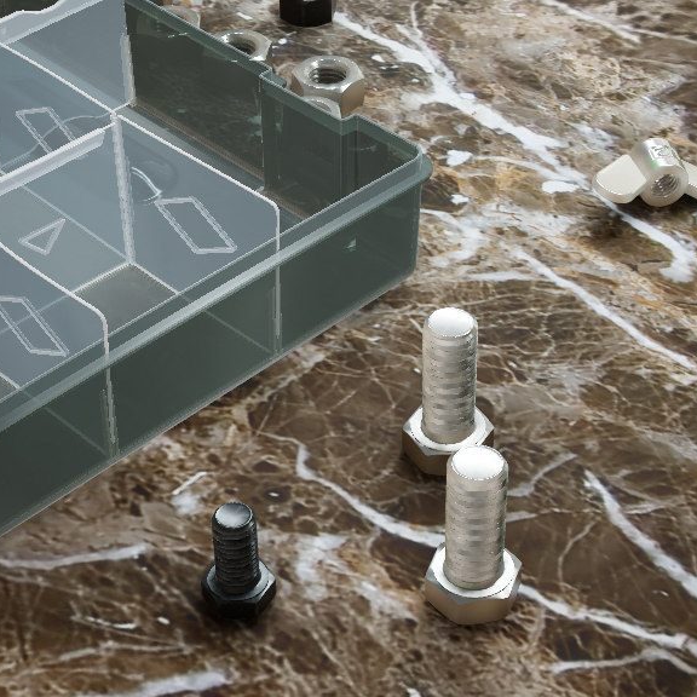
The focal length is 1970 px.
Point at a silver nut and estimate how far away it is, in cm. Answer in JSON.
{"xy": [344, 90], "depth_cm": 71.4}
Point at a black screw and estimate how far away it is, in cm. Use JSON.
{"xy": [254, 582], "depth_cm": 53.2}
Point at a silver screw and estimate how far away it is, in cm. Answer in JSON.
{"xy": [455, 430], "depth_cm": 57.1}
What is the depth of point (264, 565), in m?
0.538
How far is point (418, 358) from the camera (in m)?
0.618
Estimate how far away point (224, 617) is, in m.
0.531
